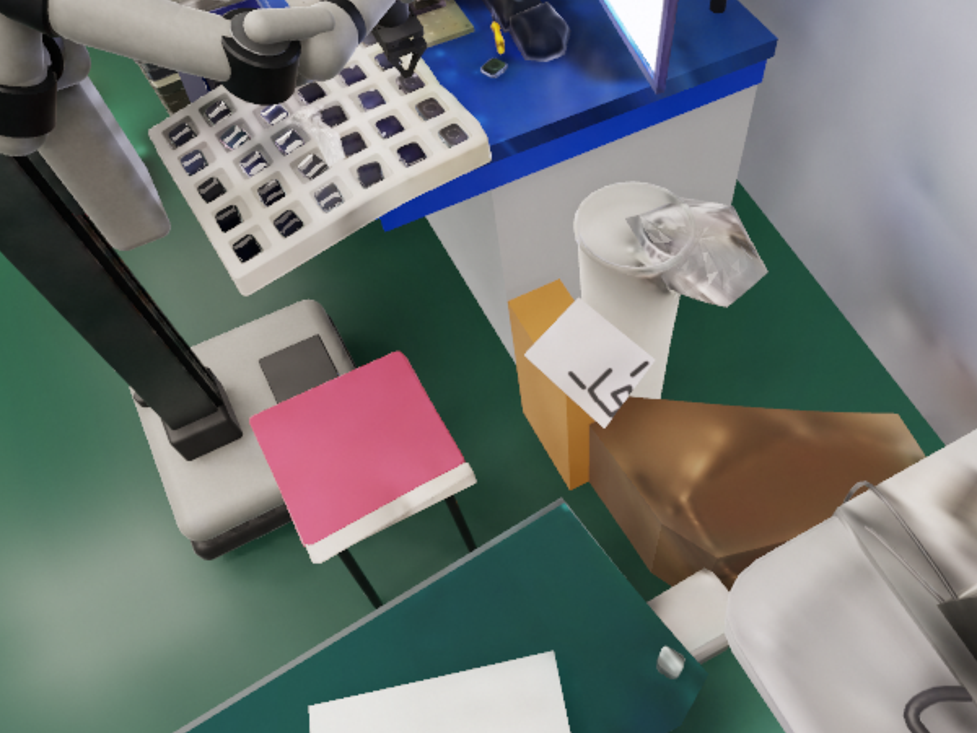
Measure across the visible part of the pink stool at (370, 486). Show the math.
Real size ≈ 31.1 cm
Edges: (293, 521), (457, 447)
Apparent size = √((457 − 293)² + (521 − 447)²) = 180 px
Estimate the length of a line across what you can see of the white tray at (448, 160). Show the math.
Real size ≈ 46.5 cm
Edges: (193, 213), (436, 78)
Apparent size = √((436 − 193)² + (213 − 78)²) = 278 px
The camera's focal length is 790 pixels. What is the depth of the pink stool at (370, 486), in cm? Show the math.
Depth = focal length × real size ÷ apparent size = 790 × 31.1 ÷ 180 = 136.5 cm
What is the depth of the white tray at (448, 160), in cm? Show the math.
Depth = focal length × real size ÷ apparent size = 790 × 46.5 ÷ 278 = 132.1 cm
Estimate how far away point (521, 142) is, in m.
1.39
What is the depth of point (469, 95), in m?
1.42
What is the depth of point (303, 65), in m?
0.93
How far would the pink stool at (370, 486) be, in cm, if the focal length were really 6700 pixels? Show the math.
Depth = focal length × real size ÷ apparent size = 6700 × 31.1 ÷ 180 = 1157.6 cm
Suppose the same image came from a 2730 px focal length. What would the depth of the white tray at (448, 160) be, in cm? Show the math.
Depth = focal length × real size ÷ apparent size = 2730 × 46.5 ÷ 278 = 456.6 cm
